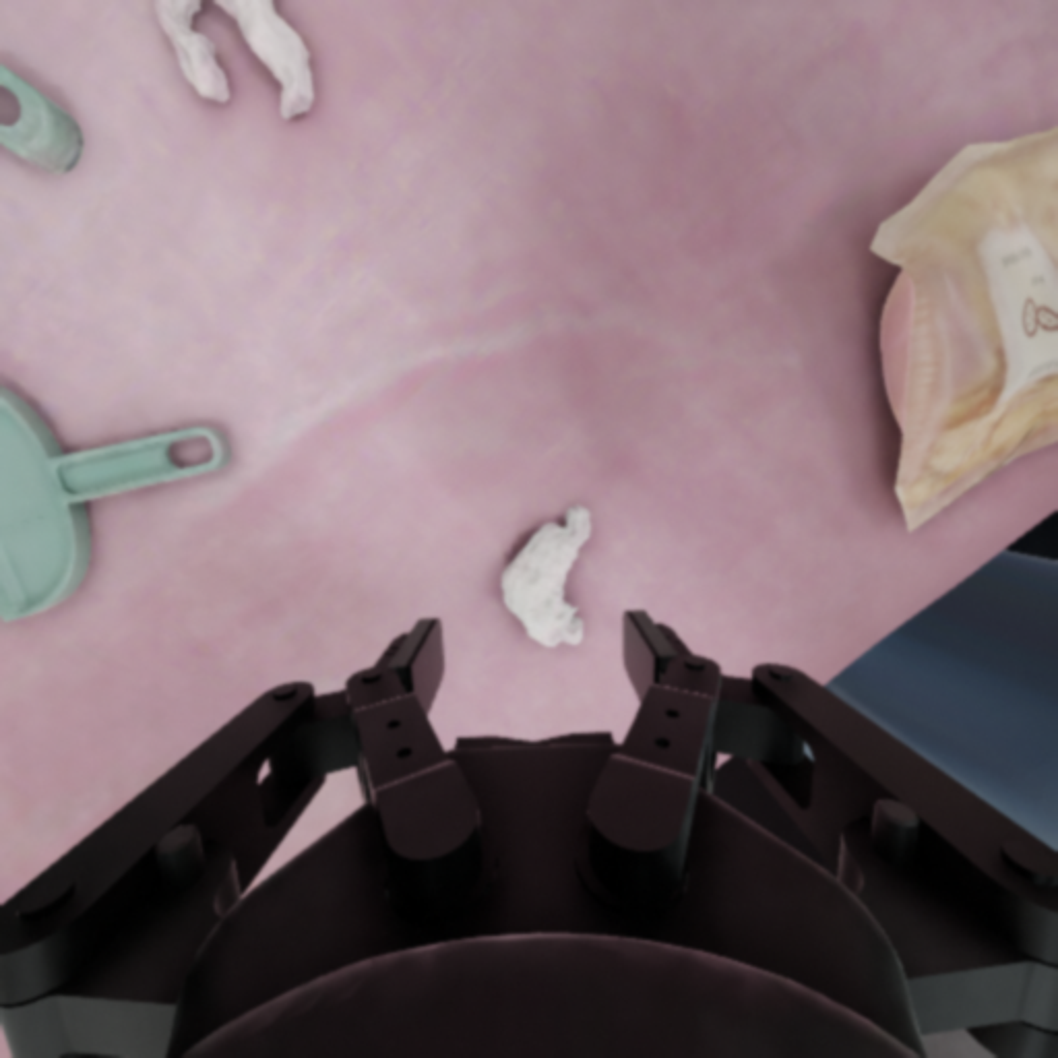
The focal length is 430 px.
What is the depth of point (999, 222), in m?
0.168
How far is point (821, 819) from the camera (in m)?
0.082
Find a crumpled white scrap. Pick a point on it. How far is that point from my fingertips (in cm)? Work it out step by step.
Where the fingertips would meet: pixel (533, 643), depth ≈ 15.3 cm
Crumpled white scrap: pixel (554, 556), depth ≈ 21.1 cm
Forward = object depth − fingertip depth = 21.1 − 15.3 = 5.8 cm
Right of the fingertips ≈ 1.1 cm
Down from the fingertips ≈ -2.6 cm
Distance = √(forward² + right² + down²) = √(5.8² + 1.1² + (-2.6)²) = 6.5 cm
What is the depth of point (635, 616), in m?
0.142
